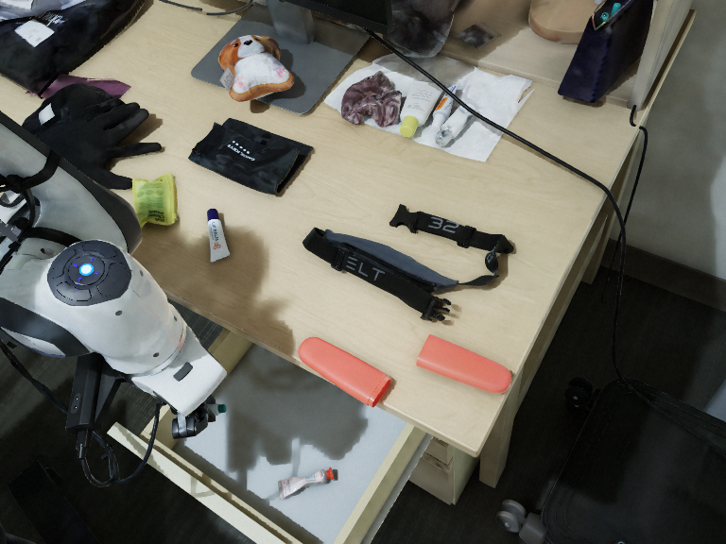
Operator: Does the red case at 366,390 or the black pouch at 273,155 sit farther from the camera?
Robot: The black pouch
Operator: Does the dark blue pouch at 601,63 or the spot at 158,125 sit farther from the camera?
Robot: The spot at 158,125
Operator: Does the spot at 650,365 or the black strap at 348,252 sit farther from the camera?
Robot: The spot at 650,365
Operator: Does the spot at 220,409 or the spot at 239,339 sit farther from the camera?
Robot: The spot at 239,339
Operator: Does the spot at 36,306 or the purple scrunchie at 387,109 sit farther from the camera?
Robot: The purple scrunchie at 387,109
